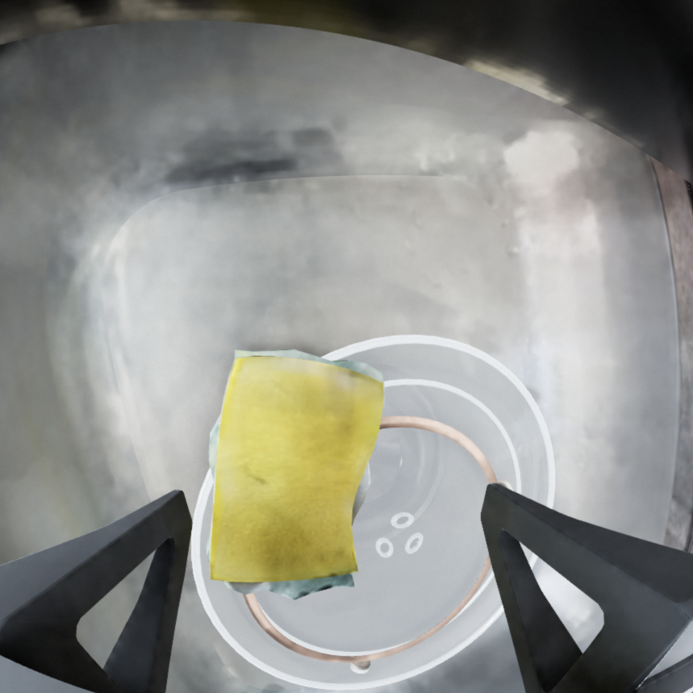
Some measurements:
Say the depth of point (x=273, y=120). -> ~6.8 inches
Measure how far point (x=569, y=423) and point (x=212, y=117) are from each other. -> ~11.3 inches
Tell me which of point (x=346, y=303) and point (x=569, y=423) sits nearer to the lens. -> point (x=346, y=303)
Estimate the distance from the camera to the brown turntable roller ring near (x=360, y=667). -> ~7.9 inches
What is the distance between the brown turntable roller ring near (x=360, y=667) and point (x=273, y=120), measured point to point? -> ~12.7 inches
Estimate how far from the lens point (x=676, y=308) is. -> ~6.7 inches
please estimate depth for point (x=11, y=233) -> ~4.5 inches
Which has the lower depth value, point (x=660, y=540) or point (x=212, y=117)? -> point (x=212, y=117)
